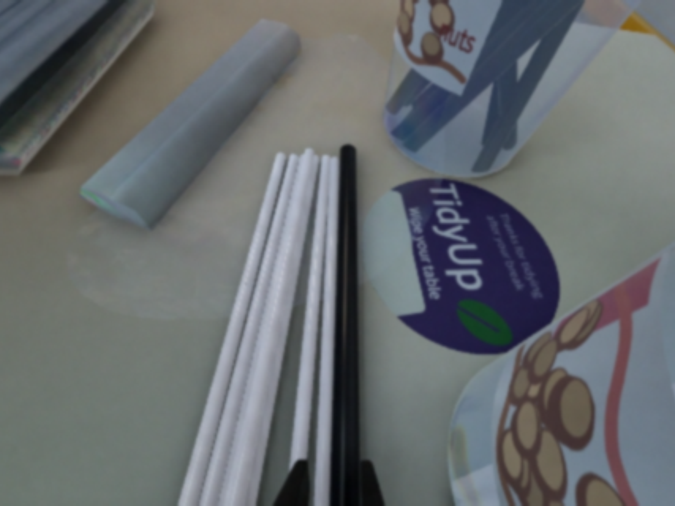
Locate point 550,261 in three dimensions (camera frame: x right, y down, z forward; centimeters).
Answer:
(13.0, 0.5, 17.8)

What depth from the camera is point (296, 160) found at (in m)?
0.198

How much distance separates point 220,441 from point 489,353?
0.122m

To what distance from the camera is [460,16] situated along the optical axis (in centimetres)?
13.4

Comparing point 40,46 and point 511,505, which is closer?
point 511,505

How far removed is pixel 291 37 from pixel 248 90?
0.278 ft

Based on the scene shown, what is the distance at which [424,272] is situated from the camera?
16.6cm

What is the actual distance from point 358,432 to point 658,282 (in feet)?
0.339

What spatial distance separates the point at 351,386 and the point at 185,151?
0.155m

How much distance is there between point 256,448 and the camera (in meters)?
0.115

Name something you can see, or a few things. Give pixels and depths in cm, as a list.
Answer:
- clear pack (171, 207): 17.5 cm
- white straw (247, 456): 11.0 cm
- black straw (350, 478): 10.7 cm

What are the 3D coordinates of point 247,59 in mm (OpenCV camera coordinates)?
(-65, -141, 228)

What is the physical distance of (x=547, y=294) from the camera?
0.165 metres

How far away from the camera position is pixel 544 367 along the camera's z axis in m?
0.072

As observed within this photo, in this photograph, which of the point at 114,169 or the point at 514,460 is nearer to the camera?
the point at 514,460

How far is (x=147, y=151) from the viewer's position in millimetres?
171

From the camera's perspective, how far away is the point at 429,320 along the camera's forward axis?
0.498 ft

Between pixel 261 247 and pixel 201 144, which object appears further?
pixel 201 144
